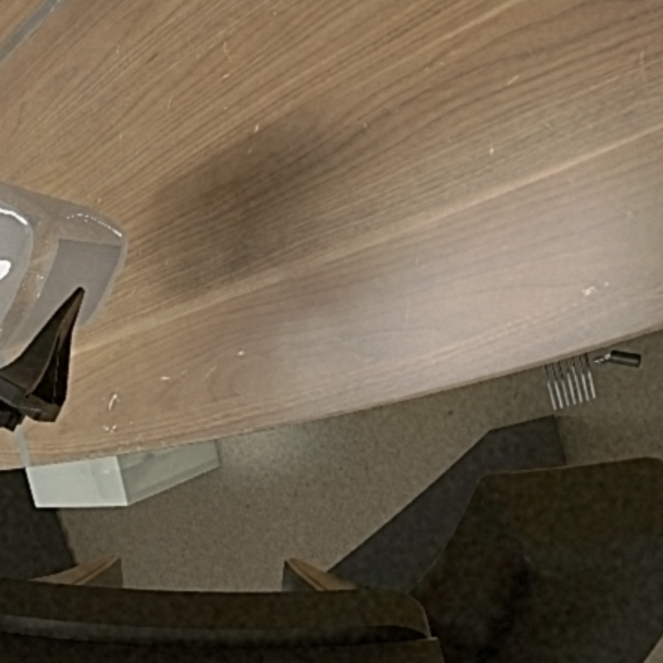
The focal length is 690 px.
Find the distance between the large plastic dispenser located at [71, 249] and the spot at pixel [542, 410]. Measure in inches. Just the number. 44.2
How far back is the spot at pixel [283, 493] relative to the spot at pixel [117, 117], as seen by the camera? Measure in inches. Just the number. 43.3
What's the range from the camera to the large plastic dispenser located at [71, 249]? Measure in inches. Just the number. 14.3
Judging from the image, how far is the spot at pixel [57, 153] from the spot at pixel [484, 413]? Measure in inches. Just the number. 39.8
Given the spot at pixel [612, 313] and the spot at pixel [57, 153], return the one farther from the camera. spot at pixel [57, 153]
Which of the spot at pixel [403, 606] and the spot at pixel [484, 413] is the camera farther from? spot at pixel [484, 413]
